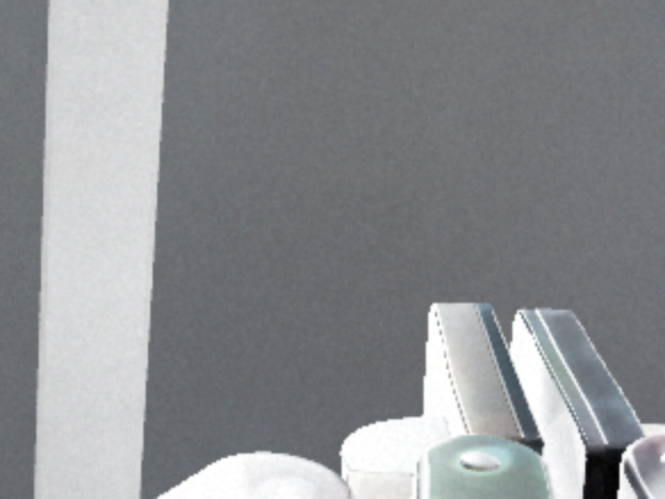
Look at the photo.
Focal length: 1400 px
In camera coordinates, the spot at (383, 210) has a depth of 185.2 cm.
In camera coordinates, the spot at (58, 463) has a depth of 153.9 cm.
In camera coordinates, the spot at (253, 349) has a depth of 188.8 cm.
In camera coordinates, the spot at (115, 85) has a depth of 140.9 cm.
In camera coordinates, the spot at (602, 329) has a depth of 196.5 cm.
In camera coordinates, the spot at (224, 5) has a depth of 172.6 cm.
